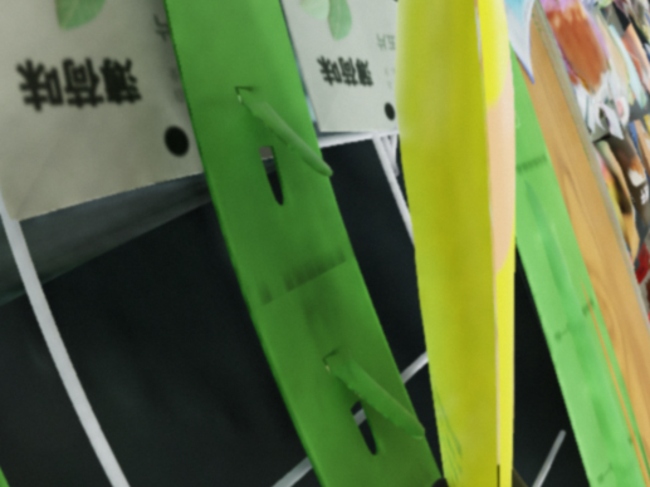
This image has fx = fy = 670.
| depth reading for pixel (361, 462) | 146 mm |
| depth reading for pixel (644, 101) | 1565 mm |
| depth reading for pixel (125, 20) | 130 mm |
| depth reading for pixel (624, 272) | 313 mm |
